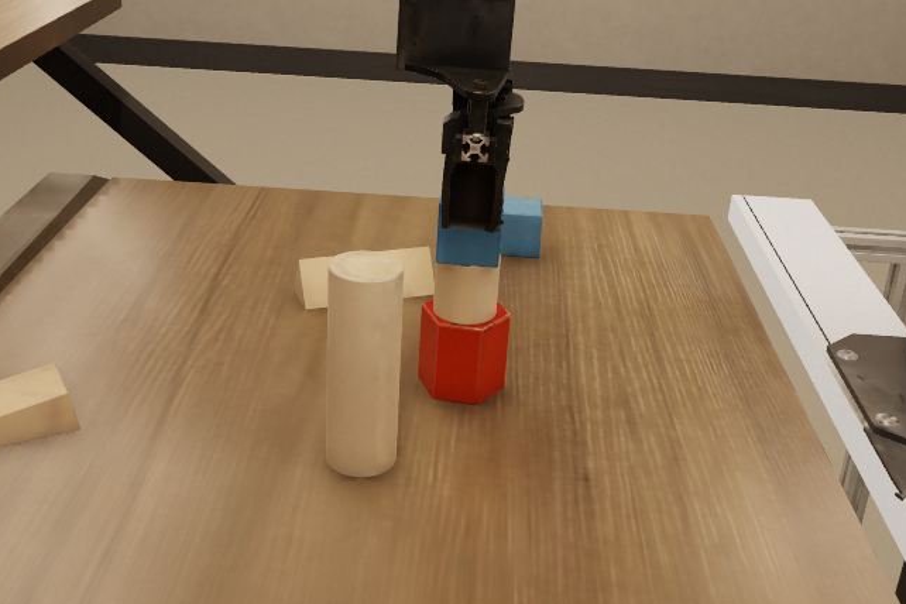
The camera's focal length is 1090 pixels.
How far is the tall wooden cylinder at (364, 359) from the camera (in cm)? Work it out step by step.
Real size ~ 9.4 cm
Opposite edges: (363, 478), (365, 251)
Apparent size = sqrt((365 - 363)**2 + (478 - 251)**2) = 227 px
Distance = focal length * real size / apparent size = 1090 * 9.4 / 227 = 45.1 cm
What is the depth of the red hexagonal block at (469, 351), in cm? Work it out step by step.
Real size ~ 4.2 cm
Opposite edges: (419, 349), (507, 354)
Apparent size = sqrt((507 - 419)**2 + (354 - 349)**2) = 88 px
Distance = focal length * real size / apparent size = 1090 * 4.2 / 88 = 52.0 cm
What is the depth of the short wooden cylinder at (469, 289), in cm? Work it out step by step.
Real size ~ 2.8 cm
Opposite edges: (435, 289), (497, 289)
Apparent size = 497 - 435 = 62 px
Distance = focal length * real size / apparent size = 1090 * 2.8 / 62 = 49.2 cm
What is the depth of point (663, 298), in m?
0.62
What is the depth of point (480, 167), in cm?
43.9
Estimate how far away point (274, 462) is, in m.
0.46
